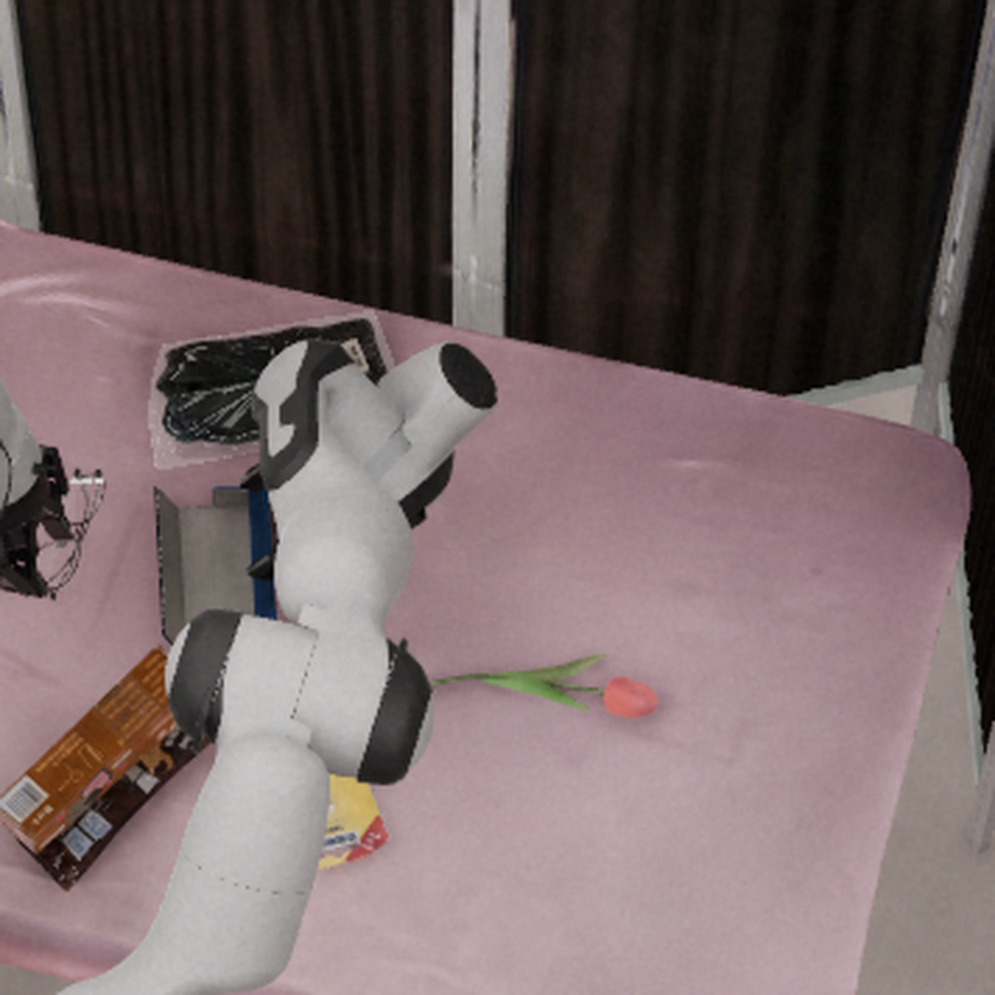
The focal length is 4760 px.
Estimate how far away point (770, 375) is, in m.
5.18
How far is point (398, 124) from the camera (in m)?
4.68
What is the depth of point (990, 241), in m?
4.88
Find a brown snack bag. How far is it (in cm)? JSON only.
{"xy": [79, 853], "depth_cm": 431.8}
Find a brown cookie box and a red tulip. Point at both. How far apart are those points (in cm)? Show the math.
Brown cookie box: at (135, 728), depth: about 429.0 cm
Red tulip: at (630, 705), depth: about 436.3 cm
Gap across the image: about 45.1 cm
Depth gap = 436.3 - 429.0 = 7.3 cm
Total distance = sqrt(gap across the image^2 + depth gap^2) = sqrt(45.1^2 + 7.3^2) = 45.7 cm
